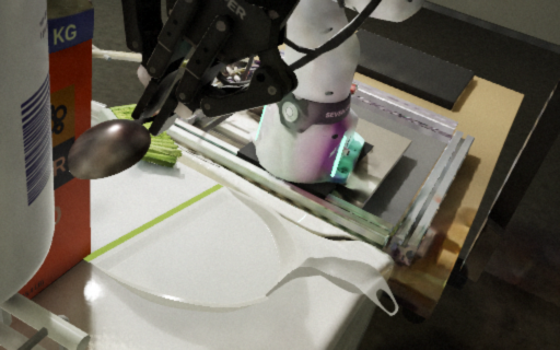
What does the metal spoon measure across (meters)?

around 0.049 metres

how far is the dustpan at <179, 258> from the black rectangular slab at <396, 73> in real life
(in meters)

around 0.945 metres

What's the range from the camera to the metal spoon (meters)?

around 0.344 metres

